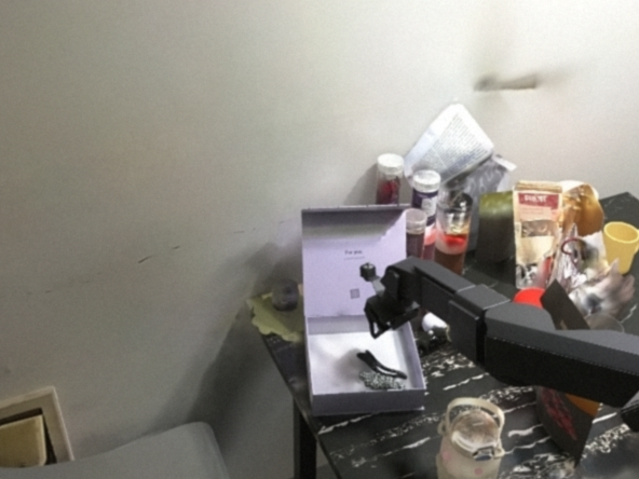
Of the cream water bottle at <476, 438> and the olive-green grey packet at <500, 234>, nearest the camera position is the cream water bottle.
The depth of the cream pouch at <544, 233> is 5.7 ft.
From the lens, the surface at <438, 175> is about 5.4 ft away.
The camera is separated from the surface at <608, 248> by 5.9 ft.
Ranking the surface at <291, 285> and the surface at <555, 289> by depth, the farther comes out as the surface at <291, 285>.
Measured from the camera, the surface at <348, 227> is 5.3 ft away.
